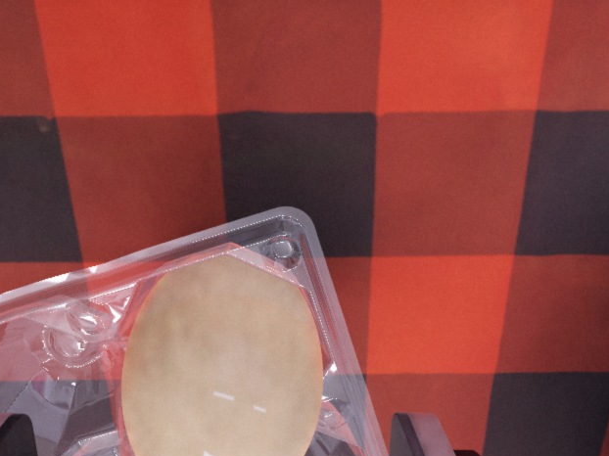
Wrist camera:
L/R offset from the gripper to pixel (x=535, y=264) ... right 8.4 centimetres
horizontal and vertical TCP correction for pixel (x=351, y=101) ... right 2.9 centimetres / up 5.5 centimetres
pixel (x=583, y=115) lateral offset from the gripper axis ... right 8.9 centimetres
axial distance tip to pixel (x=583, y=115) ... 5.9 centimetres
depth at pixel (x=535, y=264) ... 15.5 centimetres
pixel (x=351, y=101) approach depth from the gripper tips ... 5.7 centimetres
